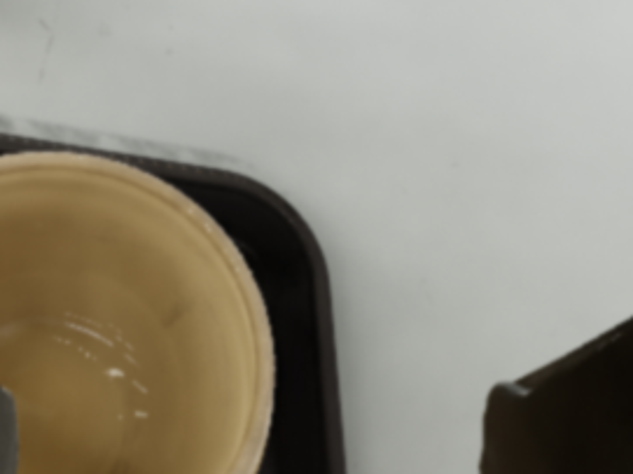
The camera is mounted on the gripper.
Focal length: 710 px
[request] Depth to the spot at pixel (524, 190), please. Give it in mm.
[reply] about 341 mm
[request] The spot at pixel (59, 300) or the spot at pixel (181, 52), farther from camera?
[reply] the spot at pixel (181, 52)
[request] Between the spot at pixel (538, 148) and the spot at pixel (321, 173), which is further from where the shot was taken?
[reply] the spot at pixel (538, 148)
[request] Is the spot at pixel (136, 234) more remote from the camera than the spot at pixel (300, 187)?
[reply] no
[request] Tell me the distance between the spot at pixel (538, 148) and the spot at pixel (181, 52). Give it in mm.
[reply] about 180 mm
